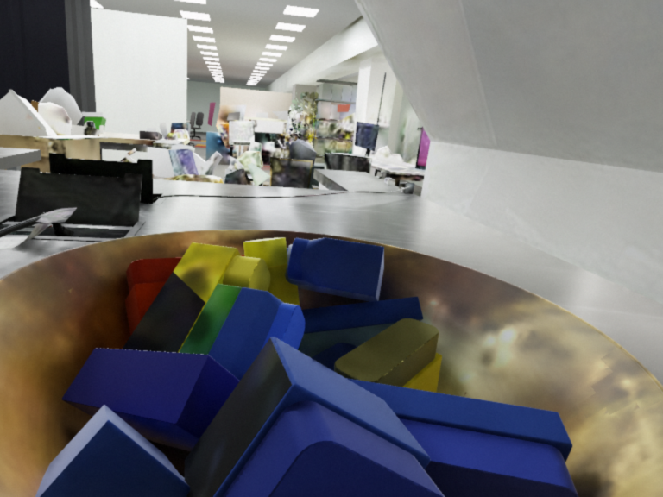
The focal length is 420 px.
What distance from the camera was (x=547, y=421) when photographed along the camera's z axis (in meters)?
0.200

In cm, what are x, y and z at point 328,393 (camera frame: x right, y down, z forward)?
(-0.1, 5.0, 14.5)

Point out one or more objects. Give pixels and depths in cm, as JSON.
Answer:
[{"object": "blue brick", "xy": [362, 261], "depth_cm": 26.5}]

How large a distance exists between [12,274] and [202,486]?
0.180 meters

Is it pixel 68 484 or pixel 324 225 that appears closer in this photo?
pixel 68 484

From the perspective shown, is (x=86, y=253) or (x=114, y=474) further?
(x=86, y=253)

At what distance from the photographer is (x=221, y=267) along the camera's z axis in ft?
0.899

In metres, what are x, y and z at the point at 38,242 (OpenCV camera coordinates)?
(-0.410, -0.009, 0.547)

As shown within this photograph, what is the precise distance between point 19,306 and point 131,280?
8.1cm

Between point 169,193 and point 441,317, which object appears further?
point 169,193

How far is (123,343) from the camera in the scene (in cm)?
29.0

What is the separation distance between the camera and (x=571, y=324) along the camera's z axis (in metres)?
0.281

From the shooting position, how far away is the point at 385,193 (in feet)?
4.195

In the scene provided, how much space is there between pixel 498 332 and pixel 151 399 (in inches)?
9.55

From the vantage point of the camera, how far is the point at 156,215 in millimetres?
755

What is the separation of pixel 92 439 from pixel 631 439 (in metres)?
0.220

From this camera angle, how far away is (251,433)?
0.135 meters

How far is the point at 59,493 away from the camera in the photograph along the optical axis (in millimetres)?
122
